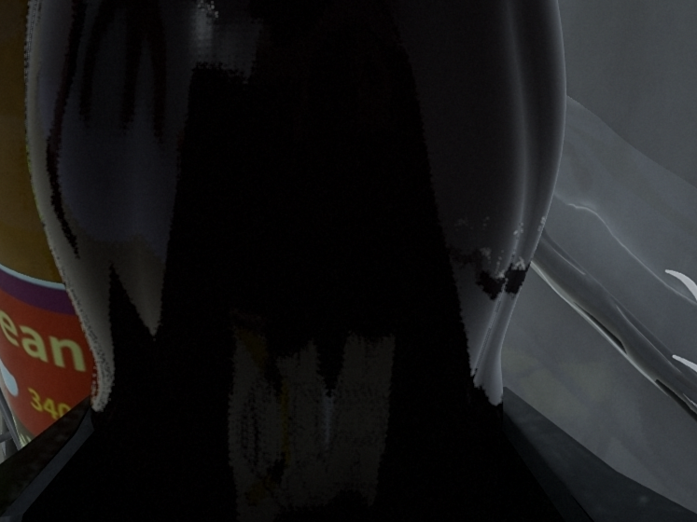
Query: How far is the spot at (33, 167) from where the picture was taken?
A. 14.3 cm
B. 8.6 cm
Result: B
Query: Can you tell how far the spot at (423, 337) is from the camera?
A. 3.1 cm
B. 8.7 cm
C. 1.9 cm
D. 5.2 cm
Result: B
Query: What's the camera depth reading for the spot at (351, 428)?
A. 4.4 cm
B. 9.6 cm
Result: B
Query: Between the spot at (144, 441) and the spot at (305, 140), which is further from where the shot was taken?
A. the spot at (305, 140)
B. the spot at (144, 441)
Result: B
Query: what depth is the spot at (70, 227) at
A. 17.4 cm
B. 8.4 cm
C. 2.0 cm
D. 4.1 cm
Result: B
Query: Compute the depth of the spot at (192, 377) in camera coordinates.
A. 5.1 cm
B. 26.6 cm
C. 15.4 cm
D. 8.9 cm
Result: D
